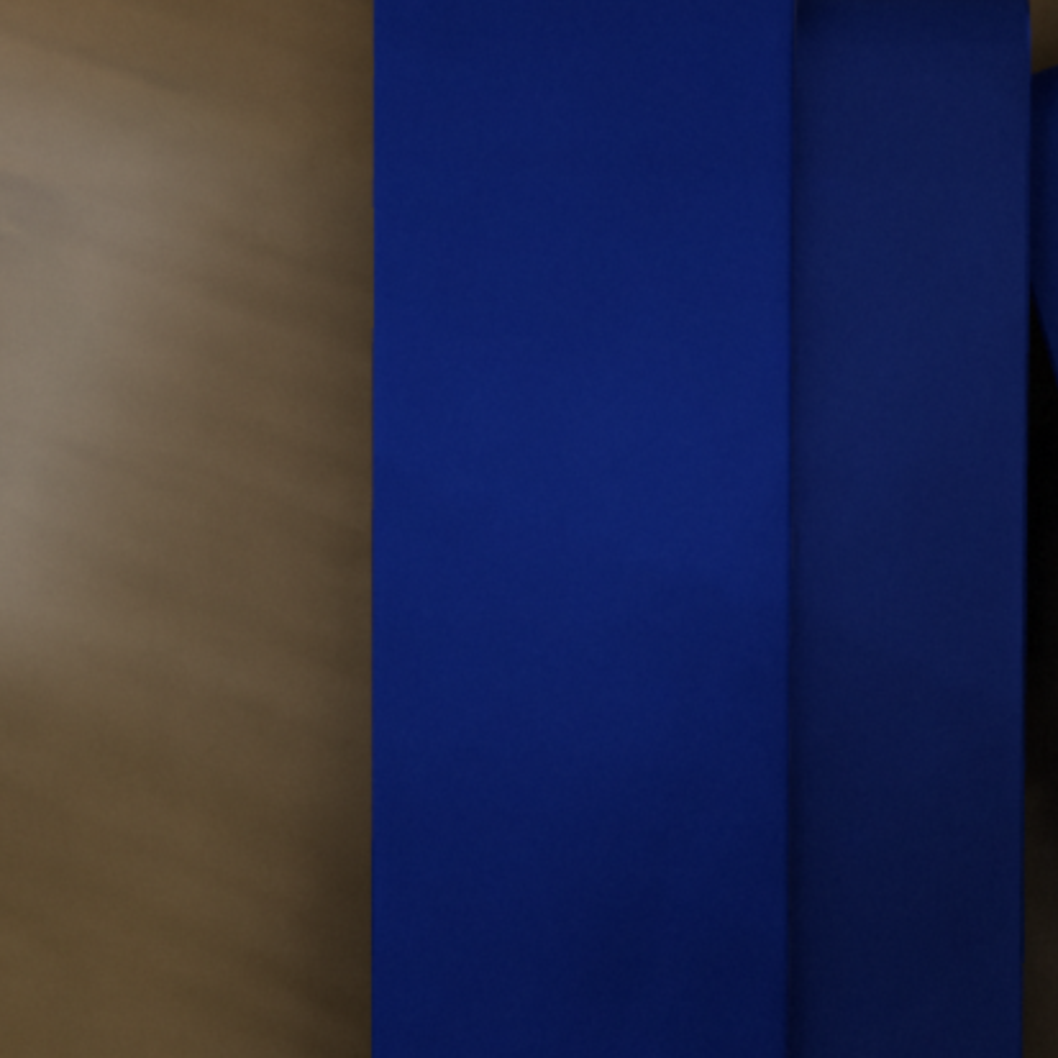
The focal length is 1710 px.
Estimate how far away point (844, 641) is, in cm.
15.2
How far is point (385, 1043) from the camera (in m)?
0.157
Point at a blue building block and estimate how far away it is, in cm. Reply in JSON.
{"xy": [721, 815], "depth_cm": 15.2}
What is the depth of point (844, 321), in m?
0.151
